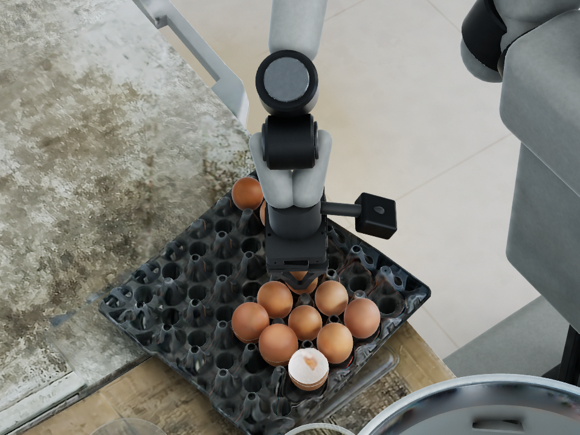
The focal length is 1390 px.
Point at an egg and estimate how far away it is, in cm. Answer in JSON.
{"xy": [338, 348], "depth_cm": 152.4}
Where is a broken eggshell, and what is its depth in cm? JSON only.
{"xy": [304, 369], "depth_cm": 154.8}
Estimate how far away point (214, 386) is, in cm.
154.7
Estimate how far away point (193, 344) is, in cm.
161.4
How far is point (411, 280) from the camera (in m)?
1.620
